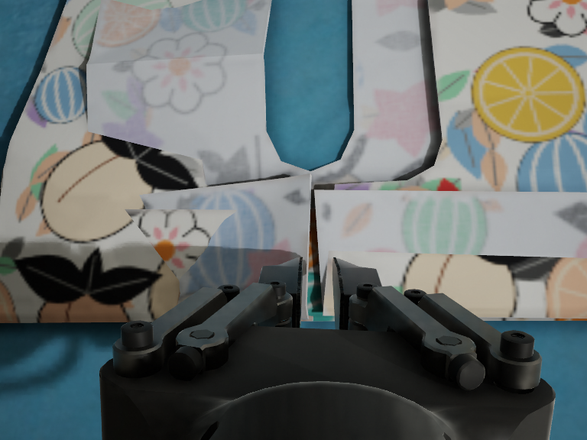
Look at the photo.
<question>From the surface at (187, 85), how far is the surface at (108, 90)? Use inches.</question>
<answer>Just about 1.6 in.</answer>
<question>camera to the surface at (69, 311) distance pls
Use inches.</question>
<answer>Roughly 10.9 in from the viewpoint.</answer>
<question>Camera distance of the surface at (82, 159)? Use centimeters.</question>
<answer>It's about 30.1 cm away.</answer>
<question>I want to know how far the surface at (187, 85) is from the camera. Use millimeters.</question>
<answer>It's 302 mm away.</answer>
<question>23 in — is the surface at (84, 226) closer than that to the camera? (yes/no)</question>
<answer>Yes</answer>
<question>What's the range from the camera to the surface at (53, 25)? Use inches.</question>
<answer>13.6 in.</answer>
